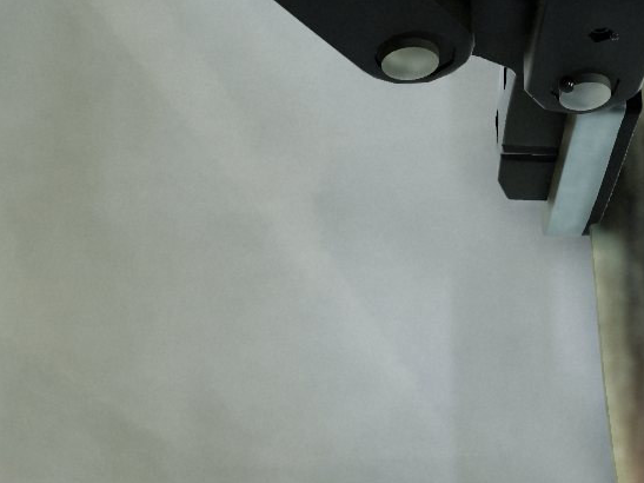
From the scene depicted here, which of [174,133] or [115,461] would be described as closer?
[115,461]

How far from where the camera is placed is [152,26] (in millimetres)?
230

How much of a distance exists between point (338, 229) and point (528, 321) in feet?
0.122

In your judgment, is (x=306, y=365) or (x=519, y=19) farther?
(x=306, y=365)

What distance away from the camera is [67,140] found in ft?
0.735

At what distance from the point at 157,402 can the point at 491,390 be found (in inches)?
2.21

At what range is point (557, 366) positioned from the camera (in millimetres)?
175

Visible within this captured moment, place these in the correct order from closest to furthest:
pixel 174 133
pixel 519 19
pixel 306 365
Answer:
pixel 519 19 → pixel 306 365 → pixel 174 133

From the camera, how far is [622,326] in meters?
0.146

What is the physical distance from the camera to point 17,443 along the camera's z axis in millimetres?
198

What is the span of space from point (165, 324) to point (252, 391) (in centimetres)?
2.1

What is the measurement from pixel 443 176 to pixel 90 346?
2.66 inches

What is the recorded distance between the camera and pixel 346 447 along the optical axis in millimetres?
180

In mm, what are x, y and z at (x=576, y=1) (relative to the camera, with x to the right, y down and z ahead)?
(23, -22, 105)

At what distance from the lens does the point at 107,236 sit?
211 millimetres

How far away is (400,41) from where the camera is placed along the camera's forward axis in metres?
0.114

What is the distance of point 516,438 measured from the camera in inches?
6.77

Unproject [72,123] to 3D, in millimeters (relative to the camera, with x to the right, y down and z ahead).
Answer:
(-48, -23, 226)

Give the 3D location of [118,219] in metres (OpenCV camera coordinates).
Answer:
(-0.037, -0.004, 0.212)

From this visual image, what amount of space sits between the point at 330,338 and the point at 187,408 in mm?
26

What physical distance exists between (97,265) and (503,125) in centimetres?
9.3

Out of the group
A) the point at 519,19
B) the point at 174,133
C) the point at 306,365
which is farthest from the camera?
the point at 174,133
